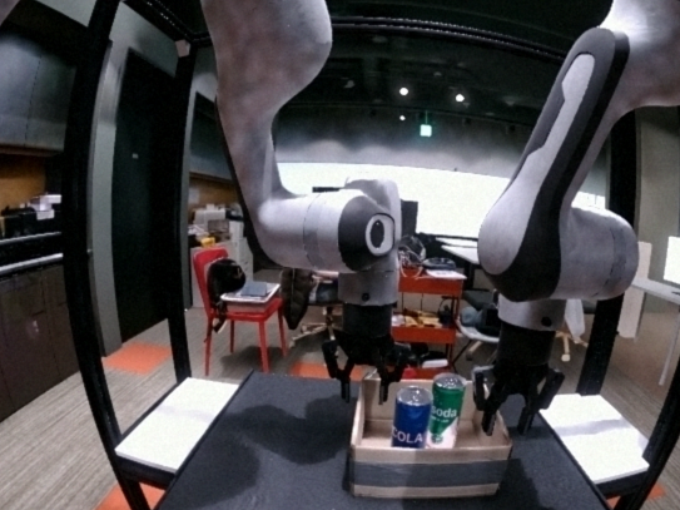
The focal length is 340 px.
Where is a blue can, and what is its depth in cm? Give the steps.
Location: (406, 435)
Edges: (393, 415), (429, 420)
Size in the image = √((429 − 393)² + (420 − 415)²) = 36 px
Real size ≈ 5.0 cm
Depth = focal length × real size ÷ size in the image = 340 × 5.0 ÷ 36 = 47.2 cm
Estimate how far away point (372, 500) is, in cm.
41.1
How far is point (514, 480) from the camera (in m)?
0.44
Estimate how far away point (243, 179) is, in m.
0.36
